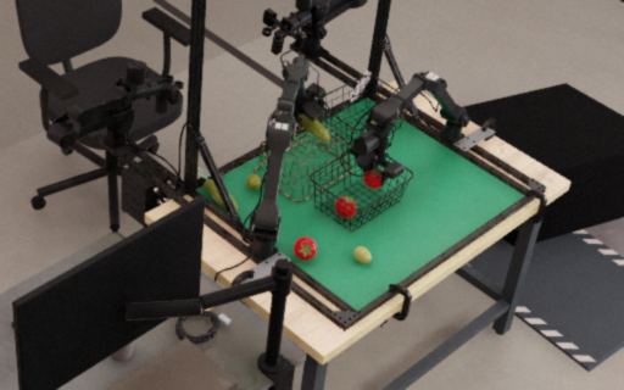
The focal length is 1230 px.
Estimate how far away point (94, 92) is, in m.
4.75
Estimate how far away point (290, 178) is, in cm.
402.8
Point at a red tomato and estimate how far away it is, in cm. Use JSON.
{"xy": [307, 252], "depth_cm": 369.1}
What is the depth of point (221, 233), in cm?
377.1
